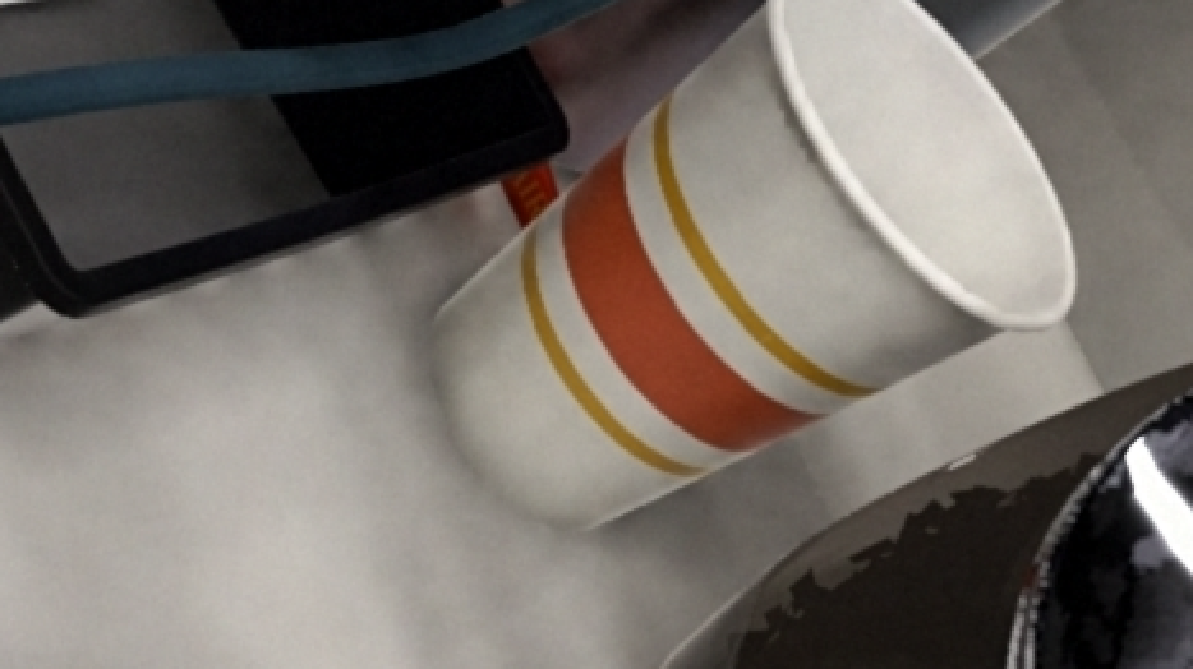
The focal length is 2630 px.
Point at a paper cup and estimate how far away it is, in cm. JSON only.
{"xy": [706, 317], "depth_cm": 50.9}
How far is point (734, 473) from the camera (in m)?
0.620
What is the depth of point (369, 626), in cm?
49.8
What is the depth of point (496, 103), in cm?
55.5
